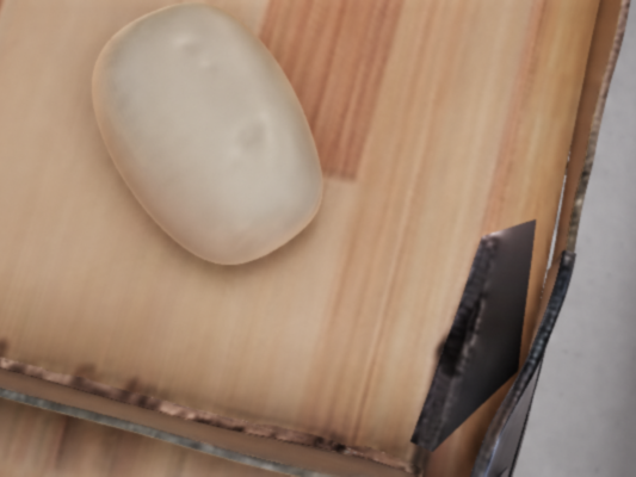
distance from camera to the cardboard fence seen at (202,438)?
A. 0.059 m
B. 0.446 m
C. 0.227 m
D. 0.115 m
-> C
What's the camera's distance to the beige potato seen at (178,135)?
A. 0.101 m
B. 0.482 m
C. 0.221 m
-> C
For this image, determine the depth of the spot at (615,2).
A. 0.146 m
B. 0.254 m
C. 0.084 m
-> B
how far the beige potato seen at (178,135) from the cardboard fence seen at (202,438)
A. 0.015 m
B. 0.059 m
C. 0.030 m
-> B
